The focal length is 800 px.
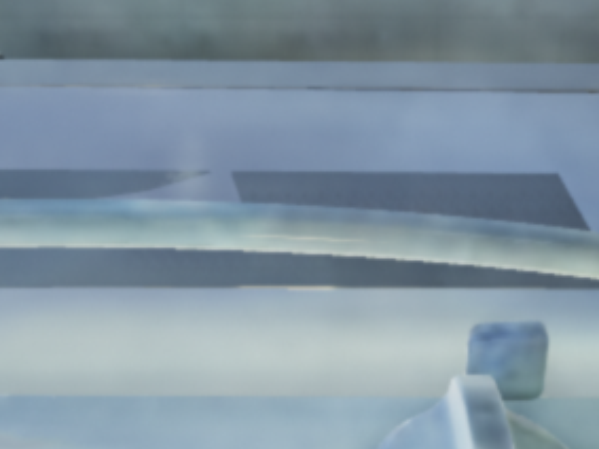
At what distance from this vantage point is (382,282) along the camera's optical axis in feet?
1.091

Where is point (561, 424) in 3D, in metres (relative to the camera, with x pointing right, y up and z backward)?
(0.074, -0.056, -0.217)

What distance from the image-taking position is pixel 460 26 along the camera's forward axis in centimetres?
96.4

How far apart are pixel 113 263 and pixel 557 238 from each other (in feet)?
0.642

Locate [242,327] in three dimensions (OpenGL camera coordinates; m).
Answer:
(-0.021, -0.038, -0.302)

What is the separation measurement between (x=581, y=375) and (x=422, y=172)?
0.233 meters

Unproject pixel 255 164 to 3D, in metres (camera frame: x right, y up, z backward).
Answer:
(-0.026, 0.036, -0.500)

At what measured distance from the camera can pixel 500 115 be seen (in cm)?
60.9

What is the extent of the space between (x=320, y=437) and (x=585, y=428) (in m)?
0.074

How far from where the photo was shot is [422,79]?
74.9 centimetres

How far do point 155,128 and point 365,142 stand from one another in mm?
153

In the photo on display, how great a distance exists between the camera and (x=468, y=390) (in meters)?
0.186

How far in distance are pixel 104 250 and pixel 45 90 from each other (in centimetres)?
39.1

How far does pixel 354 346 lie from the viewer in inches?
11.22

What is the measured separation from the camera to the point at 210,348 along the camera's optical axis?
289mm

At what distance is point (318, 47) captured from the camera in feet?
3.264

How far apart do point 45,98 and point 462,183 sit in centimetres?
38.7

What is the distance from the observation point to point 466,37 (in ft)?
3.172
